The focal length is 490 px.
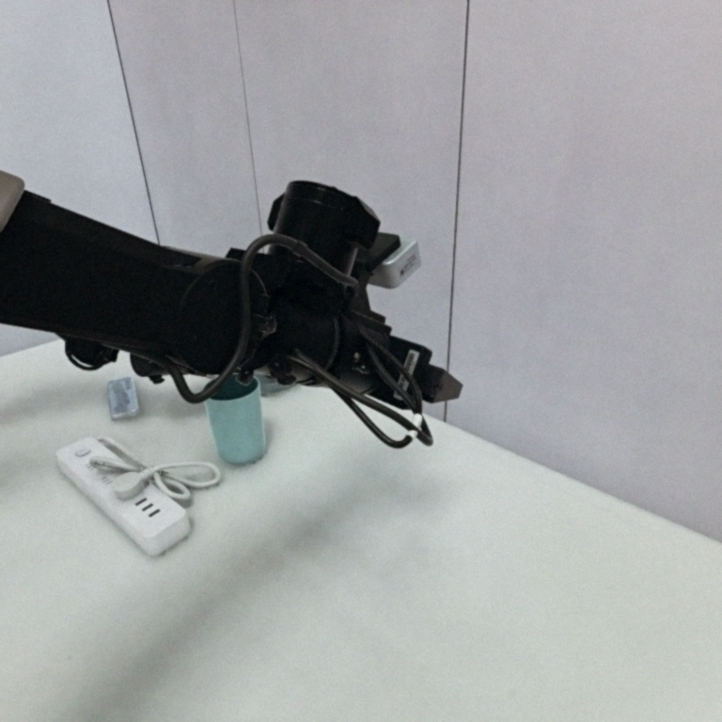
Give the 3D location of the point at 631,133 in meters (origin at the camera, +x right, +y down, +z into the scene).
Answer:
(0.243, -0.205, 0.437)

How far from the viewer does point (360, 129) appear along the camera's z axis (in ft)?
2.084

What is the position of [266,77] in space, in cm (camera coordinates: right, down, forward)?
(-14.0, -41.9, 72.0)

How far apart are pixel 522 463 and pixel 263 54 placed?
0.679 metres

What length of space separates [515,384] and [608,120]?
300 mm

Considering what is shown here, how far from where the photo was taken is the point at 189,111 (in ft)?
2.891

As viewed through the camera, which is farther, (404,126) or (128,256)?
(404,126)

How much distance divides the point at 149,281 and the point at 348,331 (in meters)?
0.153

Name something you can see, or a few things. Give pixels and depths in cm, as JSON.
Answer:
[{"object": "white power strip", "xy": [150, 530], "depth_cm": 50.6}]

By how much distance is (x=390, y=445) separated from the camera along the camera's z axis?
27.8 cm

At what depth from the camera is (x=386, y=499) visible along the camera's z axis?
1.899ft

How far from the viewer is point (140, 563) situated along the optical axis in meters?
0.505

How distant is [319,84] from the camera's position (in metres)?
0.656

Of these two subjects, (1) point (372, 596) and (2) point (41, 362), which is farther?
(2) point (41, 362)

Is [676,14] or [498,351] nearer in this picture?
[676,14]

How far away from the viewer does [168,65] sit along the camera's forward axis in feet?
2.873

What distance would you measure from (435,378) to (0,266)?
11.12 inches

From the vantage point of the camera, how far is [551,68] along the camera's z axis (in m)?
0.460
